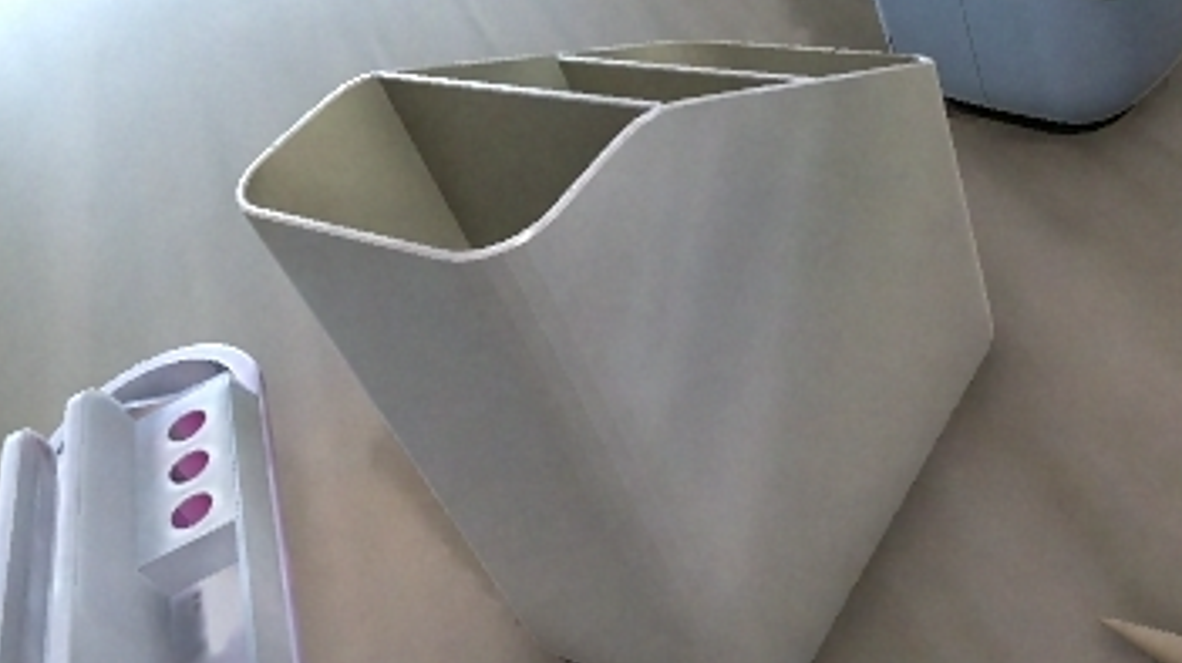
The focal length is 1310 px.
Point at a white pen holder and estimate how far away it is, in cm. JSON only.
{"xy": [493, 274], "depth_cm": 16.8}
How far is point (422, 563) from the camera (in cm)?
29.3
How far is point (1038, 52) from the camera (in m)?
0.313
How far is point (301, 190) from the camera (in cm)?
21.3
